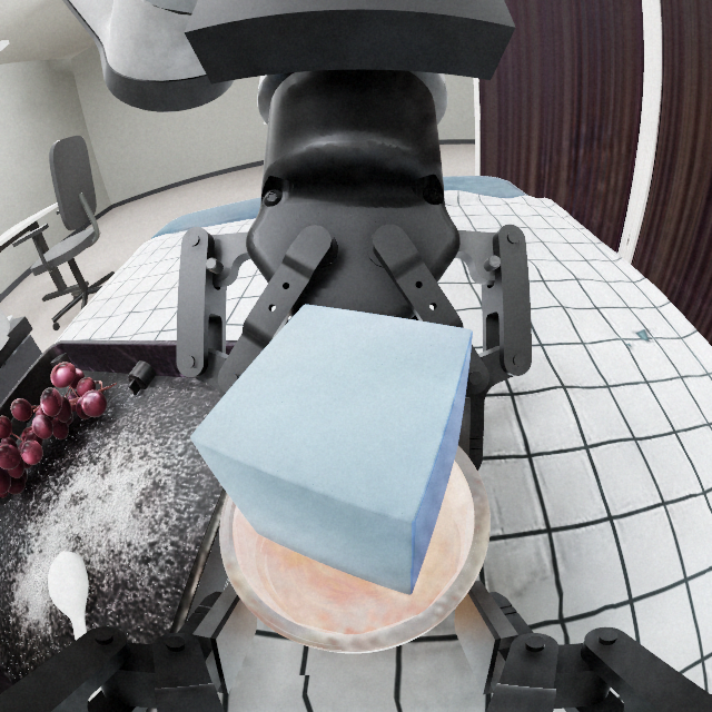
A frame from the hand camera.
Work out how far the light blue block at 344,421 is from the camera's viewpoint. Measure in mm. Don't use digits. sixty-nine millimetres
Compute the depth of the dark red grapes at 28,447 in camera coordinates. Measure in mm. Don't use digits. one hundred seventy-five millimetres
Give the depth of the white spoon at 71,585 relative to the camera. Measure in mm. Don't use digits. one hundred twenty-six millimetres
